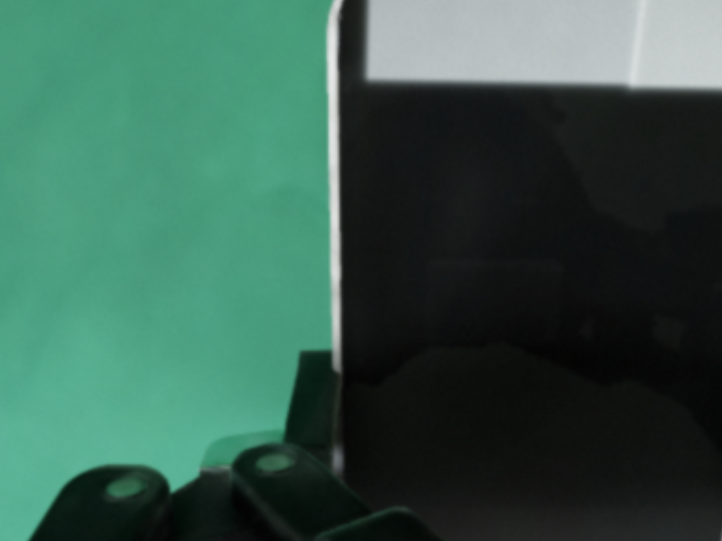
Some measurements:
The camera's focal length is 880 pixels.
As far as I can tell, the surface at [60, 36] is 10.2 inches from the camera.
Between the surface at [678, 172] and the surface at [215, 146], the one that lies farther from the camera is the surface at [215, 146].
The camera is separated from the surface at [665, 133] by 5.3 inches.
The z-distance from the camera to the surface at [709, 41] is 5.1 inches.
From the viewpoint of this photo, the surface at [685, 428] is 6.0 inches away.
